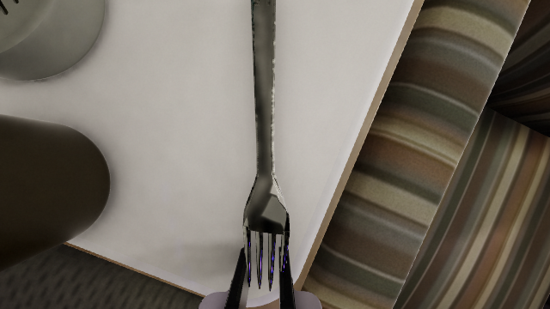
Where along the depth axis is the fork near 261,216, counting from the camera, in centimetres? 8.0 cm, roughly.
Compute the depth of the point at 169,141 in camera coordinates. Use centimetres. Looks like 11.7 cm.
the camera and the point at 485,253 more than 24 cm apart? yes
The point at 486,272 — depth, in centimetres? Approximately 39.1 cm.
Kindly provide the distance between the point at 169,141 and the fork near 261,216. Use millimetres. It's about 89 mm.
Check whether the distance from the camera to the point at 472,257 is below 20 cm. no
